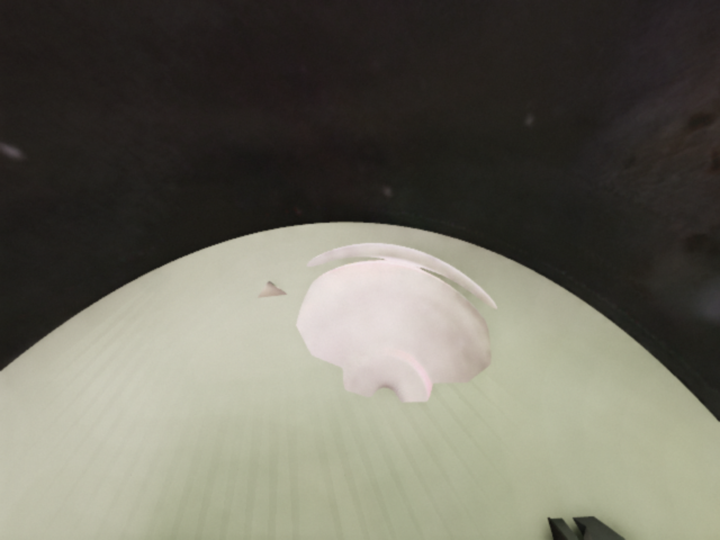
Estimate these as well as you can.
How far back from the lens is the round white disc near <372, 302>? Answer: 3.2 inches
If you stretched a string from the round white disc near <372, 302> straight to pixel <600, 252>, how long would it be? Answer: 3.3 inches
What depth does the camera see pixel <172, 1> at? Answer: 2.8 inches
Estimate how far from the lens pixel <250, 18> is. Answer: 3.0 inches
